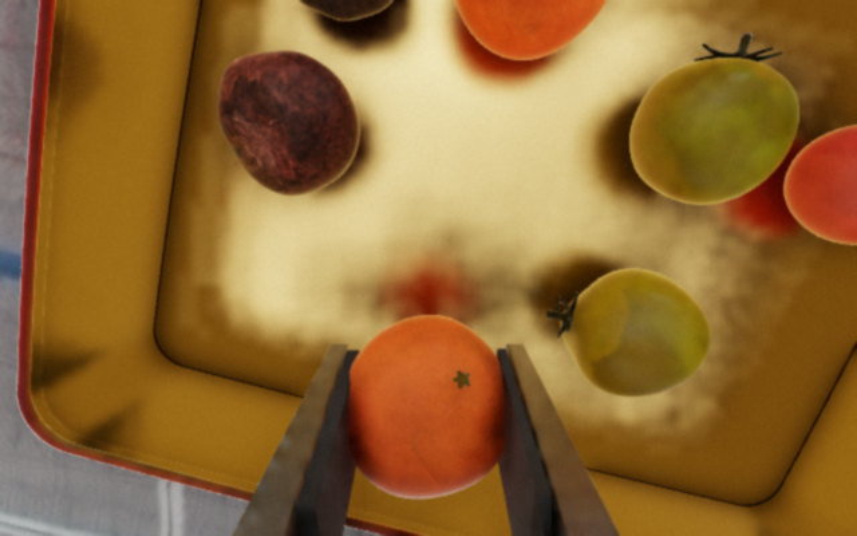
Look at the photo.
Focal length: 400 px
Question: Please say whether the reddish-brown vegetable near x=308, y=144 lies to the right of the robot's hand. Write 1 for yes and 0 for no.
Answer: 0

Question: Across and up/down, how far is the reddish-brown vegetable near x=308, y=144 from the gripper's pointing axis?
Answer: The gripper should go 2.9 cm to the left and 5.7 cm up.

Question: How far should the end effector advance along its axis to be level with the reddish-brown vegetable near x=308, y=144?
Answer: Estimated 2.1 cm.

